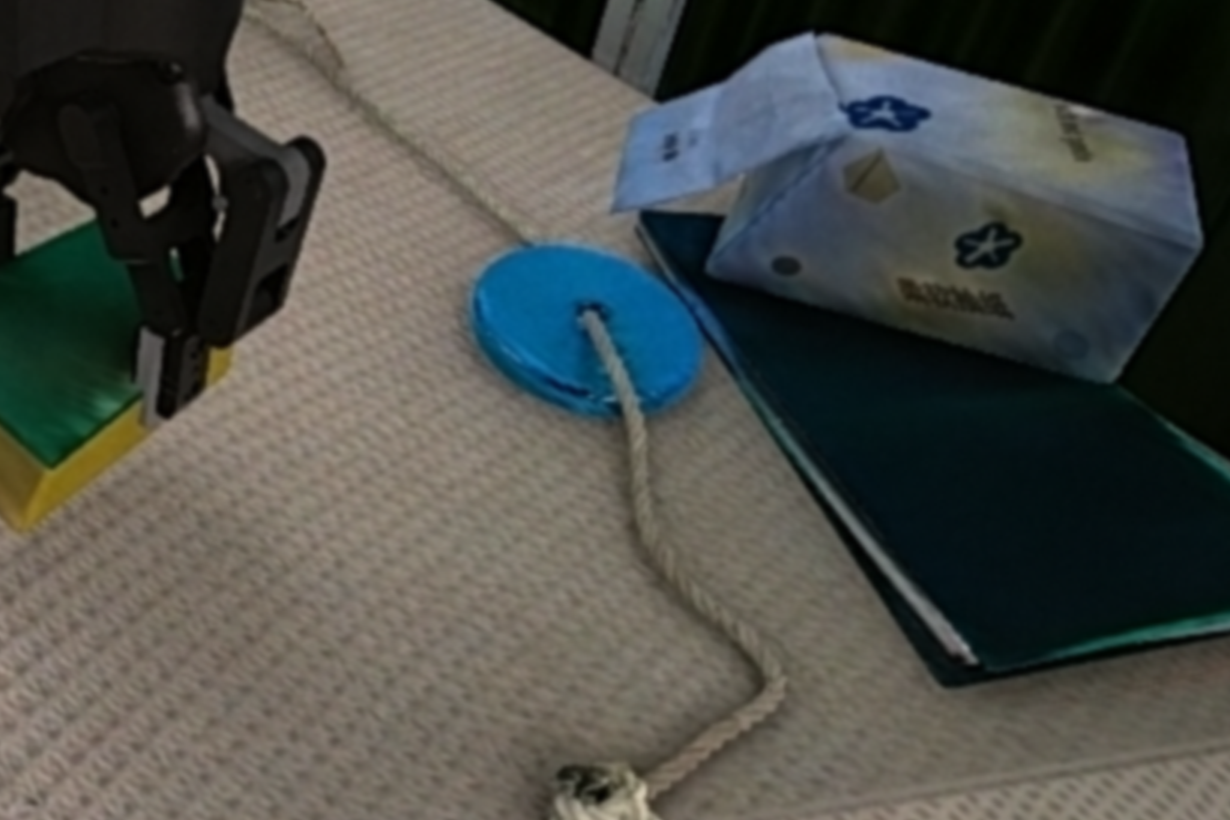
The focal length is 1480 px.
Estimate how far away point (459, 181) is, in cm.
73.5
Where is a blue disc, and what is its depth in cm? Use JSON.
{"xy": [543, 297], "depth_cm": 64.9}
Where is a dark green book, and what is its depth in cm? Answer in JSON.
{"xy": [1042, 474], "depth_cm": 64.2}
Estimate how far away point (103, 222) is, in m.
0.392
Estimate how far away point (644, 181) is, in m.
0.674
